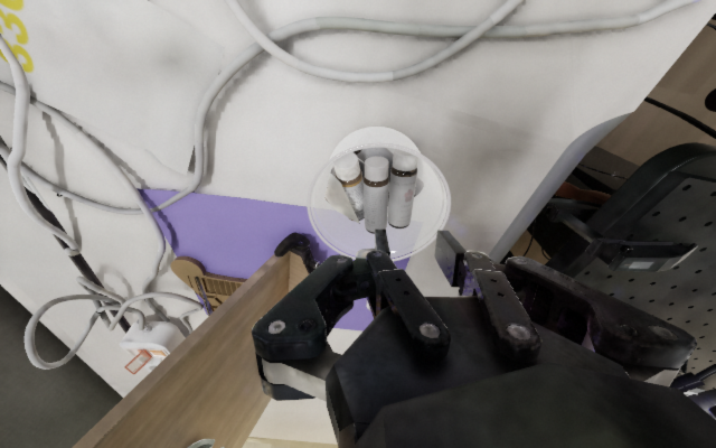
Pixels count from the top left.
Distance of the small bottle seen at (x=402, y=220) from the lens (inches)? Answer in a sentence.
The camera sees the small bottle seen at (x=402, y=220) at a depth of 9.4 in.
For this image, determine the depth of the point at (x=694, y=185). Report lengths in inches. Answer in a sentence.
The estimated depth of the point at (x=694, y=185) from the camera is 8.7 in.
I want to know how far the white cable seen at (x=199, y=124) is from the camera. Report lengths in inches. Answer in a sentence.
The camera sees the white cable seen at (x=199, y=124) at a depth of 8.5 in.
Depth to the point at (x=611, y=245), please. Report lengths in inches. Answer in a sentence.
The range from the camera to the point at (x=611, y=245) is 9.8 in.
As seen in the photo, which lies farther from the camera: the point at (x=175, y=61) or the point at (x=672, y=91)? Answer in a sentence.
Between the point at (x=672, y=91) and the point at (x=175, y=61), the one that lies farther from the camera is the point at (x=672, y=91).
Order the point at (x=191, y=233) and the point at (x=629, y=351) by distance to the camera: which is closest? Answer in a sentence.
In this photo, of the point at (x=191, y=233) and the point at (x=629, y=351), the one closer to the camera is the point at (x=629, y=351).
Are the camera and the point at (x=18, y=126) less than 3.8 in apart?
no
